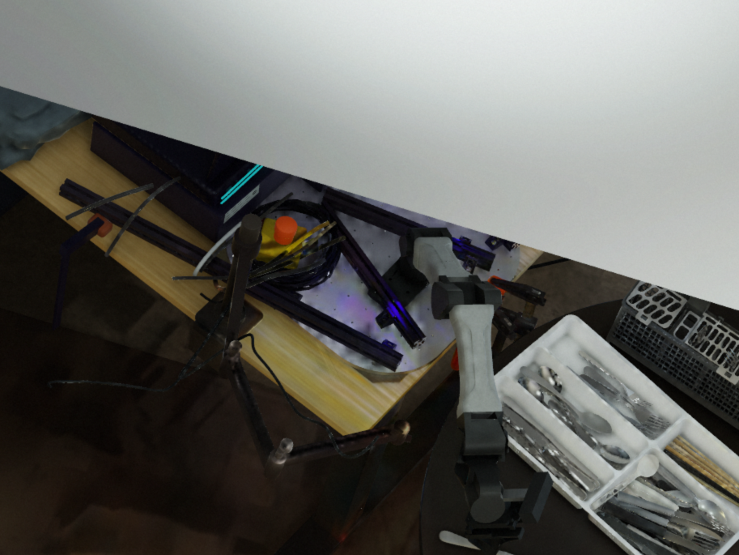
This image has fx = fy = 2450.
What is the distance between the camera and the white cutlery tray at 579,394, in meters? 4.33 metres
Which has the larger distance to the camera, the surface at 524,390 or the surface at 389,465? the surface at 389,465
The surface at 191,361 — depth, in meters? 4.02 metres
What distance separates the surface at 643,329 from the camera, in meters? 4.46 metres
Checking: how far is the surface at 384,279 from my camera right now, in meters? 4.38 metres
